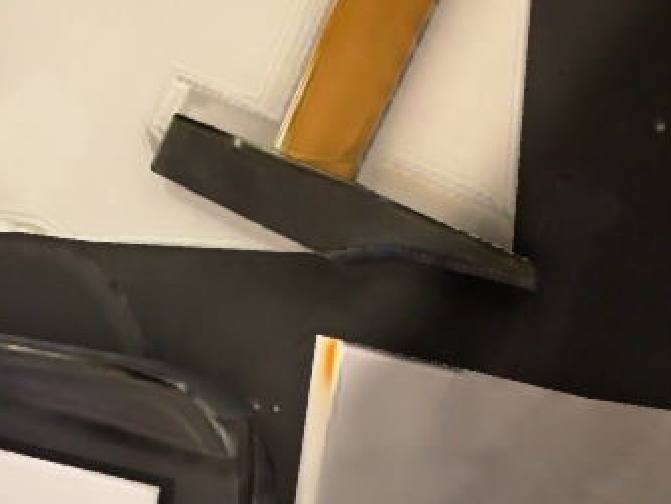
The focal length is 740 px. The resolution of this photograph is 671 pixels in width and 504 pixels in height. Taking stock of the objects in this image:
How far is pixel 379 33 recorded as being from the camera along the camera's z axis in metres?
0.167

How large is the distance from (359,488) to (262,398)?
3.4 centimetres

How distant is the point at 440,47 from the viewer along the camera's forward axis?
176mm

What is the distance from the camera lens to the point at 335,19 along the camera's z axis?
0.555ft

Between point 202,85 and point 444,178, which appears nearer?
point 444,178

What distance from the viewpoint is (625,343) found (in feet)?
0.522

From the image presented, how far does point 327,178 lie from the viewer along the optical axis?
16.5 centimetres

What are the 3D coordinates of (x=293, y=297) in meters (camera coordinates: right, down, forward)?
(-0.011, 0.012, 0.186)

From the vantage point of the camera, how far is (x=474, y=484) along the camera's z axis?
164mm

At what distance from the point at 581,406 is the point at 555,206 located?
0.044 meters

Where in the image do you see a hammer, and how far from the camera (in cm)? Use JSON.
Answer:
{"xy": [347, 79], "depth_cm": 16.8}

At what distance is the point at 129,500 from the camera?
0.529 ft

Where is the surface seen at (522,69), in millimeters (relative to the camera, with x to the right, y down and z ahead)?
(41, -40, 169)

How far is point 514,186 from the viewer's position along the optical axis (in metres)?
0.167

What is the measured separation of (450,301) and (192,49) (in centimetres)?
9.6

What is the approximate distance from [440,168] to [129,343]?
97mm
